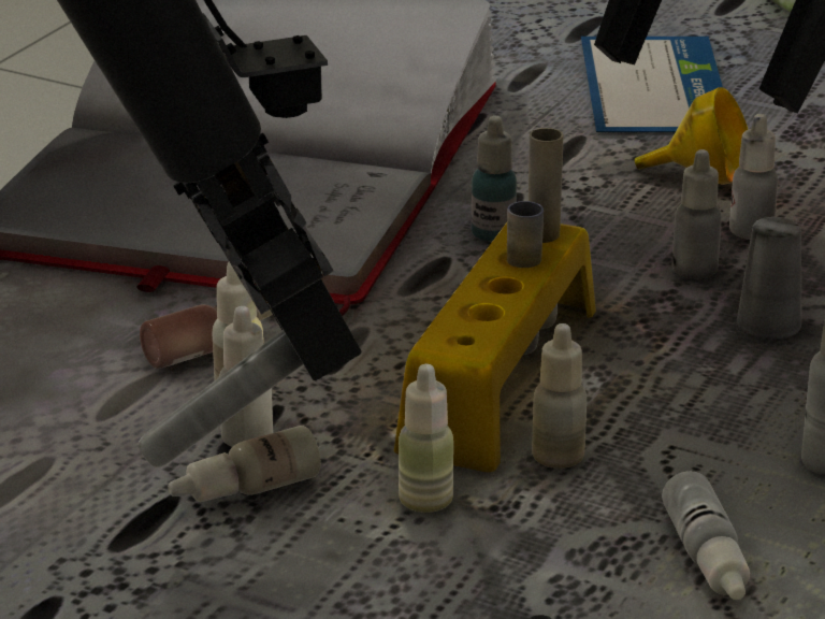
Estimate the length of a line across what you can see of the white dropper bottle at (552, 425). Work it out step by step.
Physical span ≈ 2.3 cm
Edge pixels: (532, 425), (585, 427)
Apparent span = sqrt((585 - 532)^2 + (427 - 425)^2) = 53 px
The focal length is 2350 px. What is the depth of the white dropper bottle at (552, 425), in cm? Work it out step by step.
Depth = focal length * physical span / apparent span = 2350 * 2.3 / 53 = 102.0 cm
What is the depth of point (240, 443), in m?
1.02
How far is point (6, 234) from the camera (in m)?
1.22
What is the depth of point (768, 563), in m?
0.98
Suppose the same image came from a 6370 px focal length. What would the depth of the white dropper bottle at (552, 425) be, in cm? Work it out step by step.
Depth = focal length * physical span / apparent span = 6370 * 2.3 / 53 = 276.4 cm
